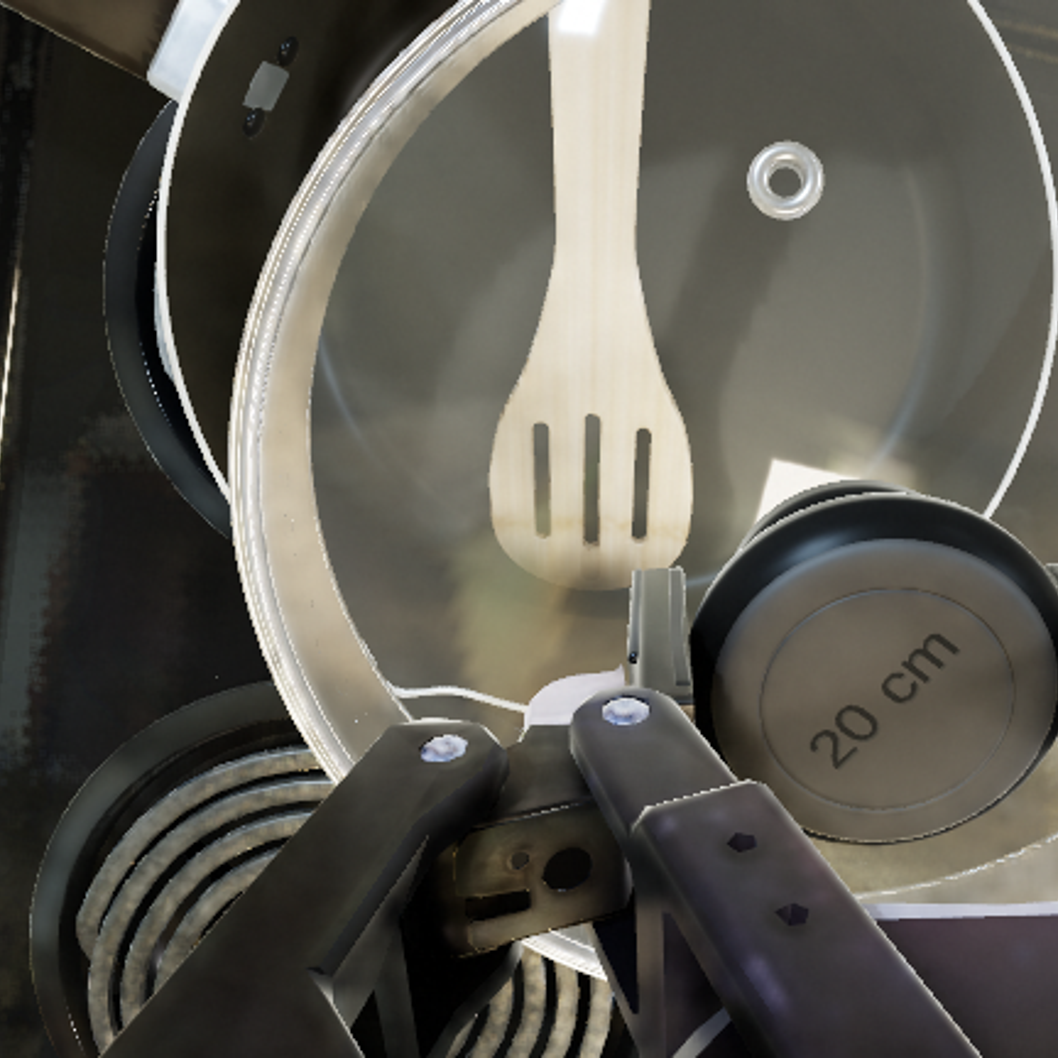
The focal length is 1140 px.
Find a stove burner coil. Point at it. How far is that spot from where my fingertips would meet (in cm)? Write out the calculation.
Where the fingertips would meet: at (856, 620), depth ≈ 16.8 cm
Stove burner coil: at (175, 892), depth ≈ 39.7 cm
Ahead = object depth - fingertip depth = 39.7 - 16.8 = 22.9 cm
Right of the fingertips ≈ -20.0 cm
Down from the fingertips ≈ 11.3 cm
Total distance = sqrt(ahead^2 + right^2 + down^2) = sqrt(22.9^2 + (-20.0)^2 + 11.3^2) = 32.4 cm
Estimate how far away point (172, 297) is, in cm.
26.3
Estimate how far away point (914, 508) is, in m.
0.141
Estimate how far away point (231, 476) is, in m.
0.189
